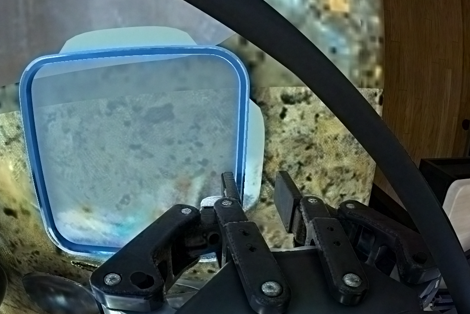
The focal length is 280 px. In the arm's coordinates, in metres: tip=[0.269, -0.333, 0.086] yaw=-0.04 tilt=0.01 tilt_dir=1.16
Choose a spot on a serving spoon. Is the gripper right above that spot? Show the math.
Serving spoon: at (68, 298)
Going straight down, the gripper lands at: (245, 163)
Gap right in the picture ≈ -0.178 m
Gap up in the picture ≈ -0.161 m
Picture right, in the arm's axes = (cos(yaw), sin(yaw)) = (cos(-0.04), sin(-0.04)) = (0.999, -0.040)
Picture up, in the arm's axes = (-sin(yaw), cos(yaw)) = (0.040, 0.999)
Move = gap right · picture right + gap up · picture up = -0.178 · (0.999, -0.040) + (-0.161) · (0.040, 0.999) = (-0.184, -0.154) m
Goal = tip + move = (0.269, -0.333) + (-0.184, -0.154) = (0.085, -0.487) m
Length of the move = √((-0.184)² + (-0.154)²) = 0.240 m
Lined up (within 0.02 m)? 0.240 ≥ 0.02, so no
